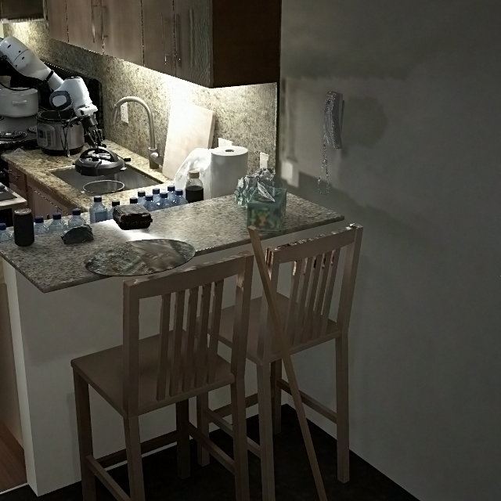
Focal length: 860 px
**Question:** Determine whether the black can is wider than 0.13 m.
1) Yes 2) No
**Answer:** 2

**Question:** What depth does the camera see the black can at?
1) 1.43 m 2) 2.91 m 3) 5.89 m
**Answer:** 2

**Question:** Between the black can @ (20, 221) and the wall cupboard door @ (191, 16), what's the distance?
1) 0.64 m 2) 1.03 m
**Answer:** 2

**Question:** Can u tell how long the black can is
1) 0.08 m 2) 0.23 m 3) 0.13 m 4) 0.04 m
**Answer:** 3

